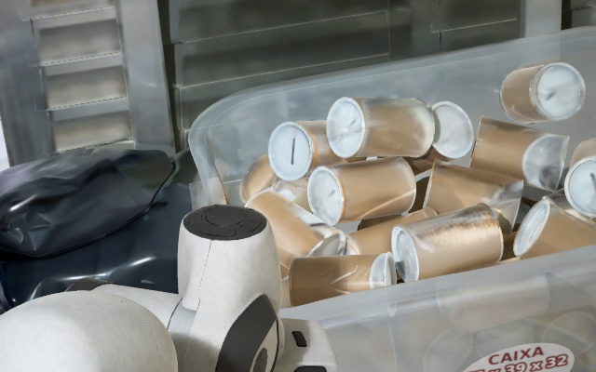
For my depth test, please say which of the spot at pixel [441, 158] and the spot at pixel [262, 360] is the farther object.
spot at pixel [441, 158]

Guess how far the brown cylinder seen at [410, 118] is from the lens. Answer in meters. Leave out the unit.
1.8

Tell me the distance from the camera to the black plastic bag seen at [34, 196]. Answer in meters. Leave out the unit.
1.8

I'd like the distance from the camera to the spot at pixel [518, 130]. Answer in meters. Leave out the unit.
1.8

